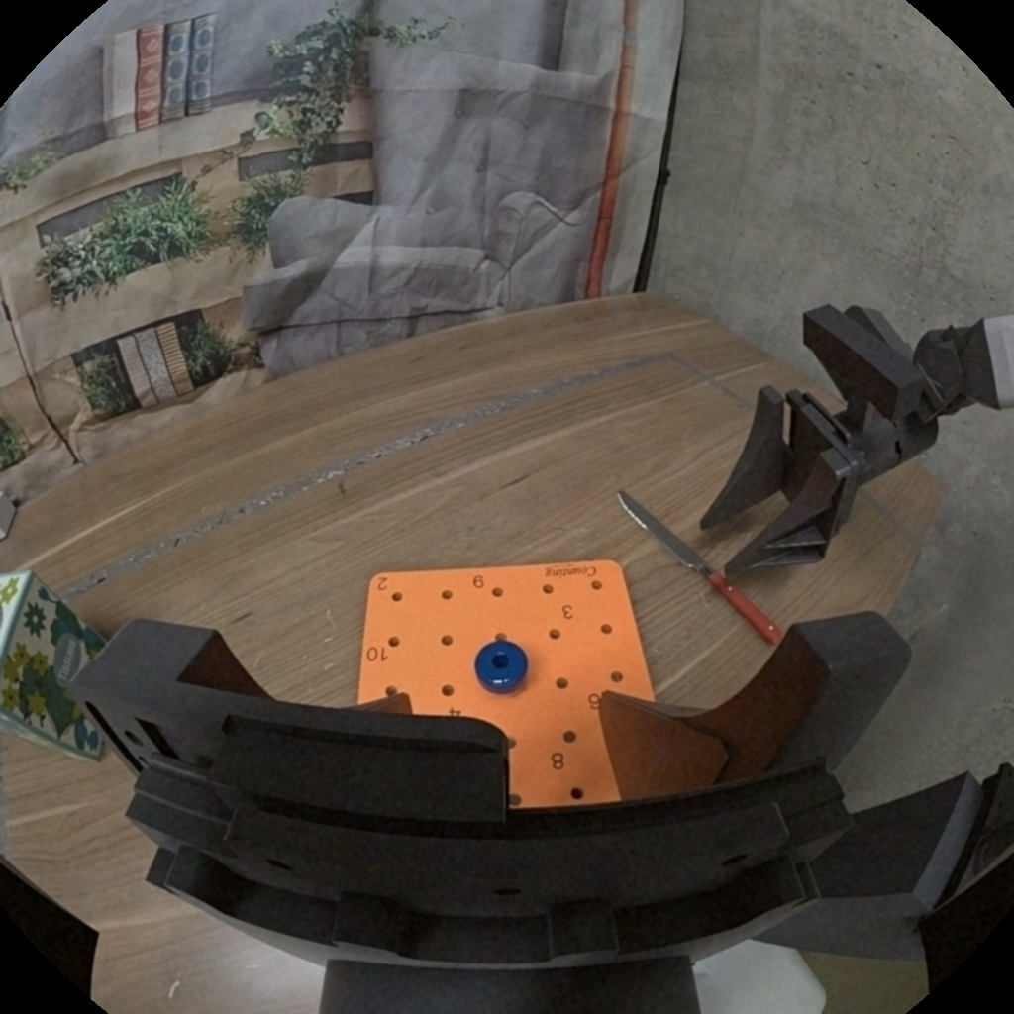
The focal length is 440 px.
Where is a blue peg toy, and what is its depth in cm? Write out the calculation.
Position in the image: (496, 662)
Edge pixels: (474, 667), (528, 667)
Size in pixels = 528 − 474 = 54 px
Physical size ≈ 3.3 cm
Distance = focal length × physical size ÷ size in pixels = 440 × 3.3 ÷ 54 = 26.9 cm
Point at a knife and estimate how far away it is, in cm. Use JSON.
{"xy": [758, 618], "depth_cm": 32.1}
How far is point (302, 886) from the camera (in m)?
0.029
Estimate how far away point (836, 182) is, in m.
0.428
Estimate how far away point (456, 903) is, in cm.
2.9
